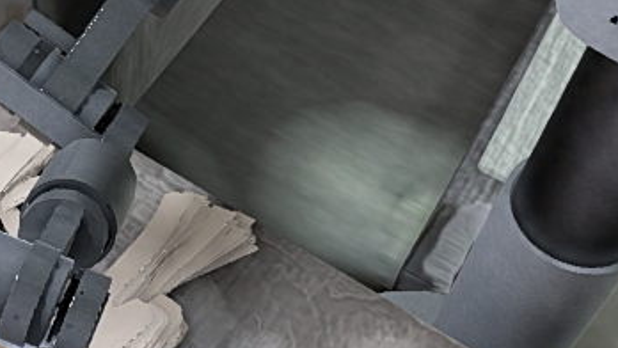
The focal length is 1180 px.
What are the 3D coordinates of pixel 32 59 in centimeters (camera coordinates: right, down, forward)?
(-22.9, -9.5, 97.1)

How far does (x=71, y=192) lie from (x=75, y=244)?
0.119 ft

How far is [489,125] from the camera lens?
2355mm

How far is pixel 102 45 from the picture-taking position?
99.4 cm

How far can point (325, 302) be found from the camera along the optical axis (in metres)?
1.231

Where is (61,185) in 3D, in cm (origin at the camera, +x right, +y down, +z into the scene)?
(-17.6, 0.8, 83.1)

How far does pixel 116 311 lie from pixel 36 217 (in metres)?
0.349

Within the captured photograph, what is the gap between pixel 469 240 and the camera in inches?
85.82

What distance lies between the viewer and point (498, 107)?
2.387 metres

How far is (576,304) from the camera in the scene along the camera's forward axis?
126.2 cm

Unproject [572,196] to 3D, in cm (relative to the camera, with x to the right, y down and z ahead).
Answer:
(25.2, 2.2, 114.7)

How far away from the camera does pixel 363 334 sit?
1215 millimetres

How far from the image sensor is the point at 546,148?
3.817 feet

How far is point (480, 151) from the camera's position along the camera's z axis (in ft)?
7.581

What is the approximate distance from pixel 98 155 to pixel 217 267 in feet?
1.226
